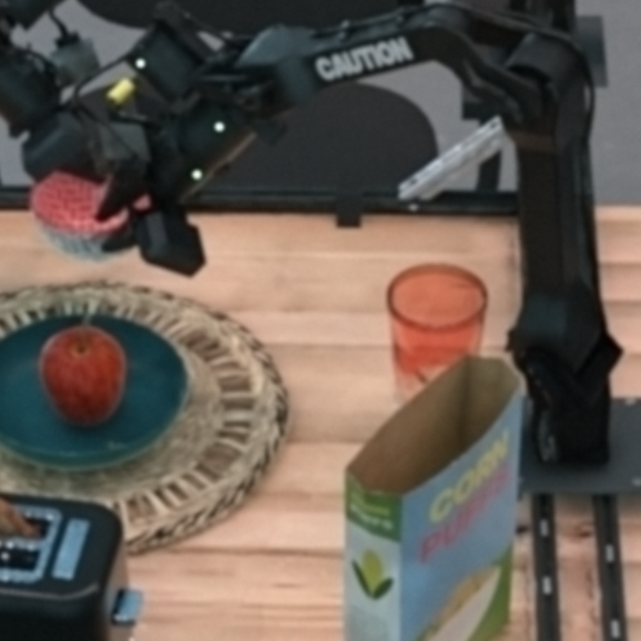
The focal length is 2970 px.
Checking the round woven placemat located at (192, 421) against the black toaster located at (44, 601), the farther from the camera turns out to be the round woven placemat.
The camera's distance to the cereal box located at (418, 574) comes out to 2.29 meters.
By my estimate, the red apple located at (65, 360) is 2.61 meters from the camera.
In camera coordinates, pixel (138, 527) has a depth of 2.57 meters.
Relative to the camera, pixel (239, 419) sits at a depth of 2.67 meters.
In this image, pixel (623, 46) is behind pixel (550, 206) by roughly 2.12 meters.
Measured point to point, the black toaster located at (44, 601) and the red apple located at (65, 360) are 0.38 meters apart.
